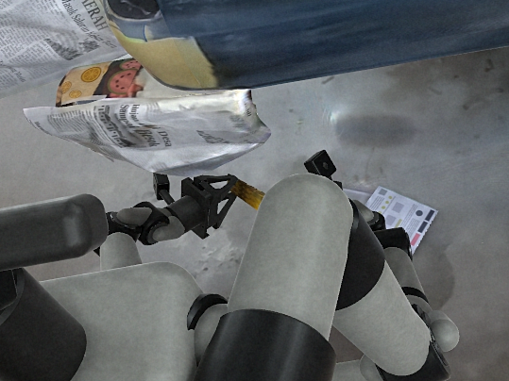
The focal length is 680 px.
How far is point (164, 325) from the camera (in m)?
0.48
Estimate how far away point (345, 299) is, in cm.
58.1
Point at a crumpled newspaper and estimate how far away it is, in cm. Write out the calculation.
Location: (221, 129)
Edge pixels: (56, 92), (260, 146)
Apparent size = sqrt((260 - 56)^2 + (146 - 92)^2) = 211 px
Physical size: about 27.6 cm
Distance = focal length * physical size / apparent size = 680 * 27.6 / 211 = 88.9 cm
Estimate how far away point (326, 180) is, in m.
0.57
